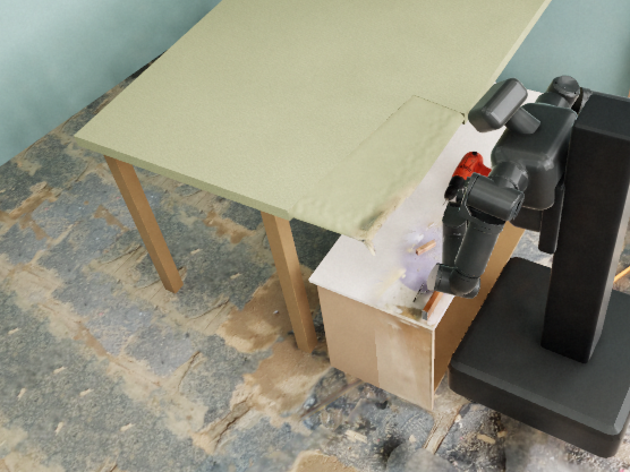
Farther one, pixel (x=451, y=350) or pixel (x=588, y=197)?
pixel (x=451, y=350)
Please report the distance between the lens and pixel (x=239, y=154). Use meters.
2.42
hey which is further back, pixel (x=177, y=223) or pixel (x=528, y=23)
pixel (x=177, y=223)
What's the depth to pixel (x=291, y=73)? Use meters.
2.68
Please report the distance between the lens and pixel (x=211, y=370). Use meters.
2.98
